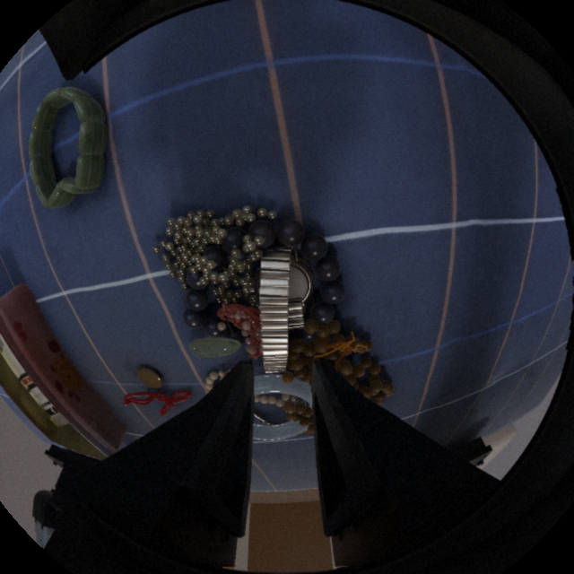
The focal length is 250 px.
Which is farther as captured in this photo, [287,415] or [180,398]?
[180,398]

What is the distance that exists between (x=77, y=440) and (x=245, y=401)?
33.7 centimetres

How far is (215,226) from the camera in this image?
0.369 ft

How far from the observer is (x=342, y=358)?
14.9 centimetres

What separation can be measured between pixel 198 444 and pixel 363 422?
0.035 meters

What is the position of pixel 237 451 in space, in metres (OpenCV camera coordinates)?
(-0.017, 0.056, 0.070)

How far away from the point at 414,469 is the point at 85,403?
275 millimetres

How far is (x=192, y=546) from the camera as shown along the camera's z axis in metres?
0.026

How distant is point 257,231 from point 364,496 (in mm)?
103

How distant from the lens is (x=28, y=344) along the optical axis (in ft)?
0.397

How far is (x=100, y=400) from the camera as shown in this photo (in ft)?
0.620

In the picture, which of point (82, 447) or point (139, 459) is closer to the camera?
point (139, 459)

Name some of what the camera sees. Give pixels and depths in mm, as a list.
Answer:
- brown wooden prayer beads (375, 382): 158 mm
- silver metal band watch (282, 303): 118 mm
- green jade bracelet (91, 118): 75 mm
- metallic bead chain (206, 235): 114 mm
- metal tin box (50, 359): 142 mm
- dark bead bracelet (330, 266): 119 mm

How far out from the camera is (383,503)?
2.7 centimetres

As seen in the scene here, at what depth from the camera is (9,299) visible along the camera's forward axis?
4.32 inches

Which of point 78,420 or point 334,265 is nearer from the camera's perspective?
point 334,265

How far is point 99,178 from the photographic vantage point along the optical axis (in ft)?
0.322

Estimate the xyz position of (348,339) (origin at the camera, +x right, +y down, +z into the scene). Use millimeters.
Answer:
(38, 32, 147)
